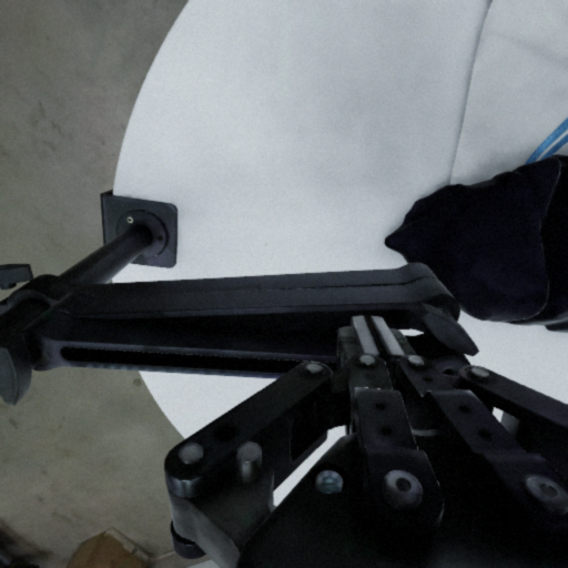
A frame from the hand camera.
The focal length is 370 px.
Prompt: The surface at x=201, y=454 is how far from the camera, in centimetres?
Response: 8.3 centimetres.

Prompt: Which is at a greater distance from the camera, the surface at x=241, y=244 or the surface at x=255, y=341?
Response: The surface at x=241, y=244.

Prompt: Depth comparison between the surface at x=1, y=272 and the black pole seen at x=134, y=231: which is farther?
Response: The black pole seen at x=134, y=231.

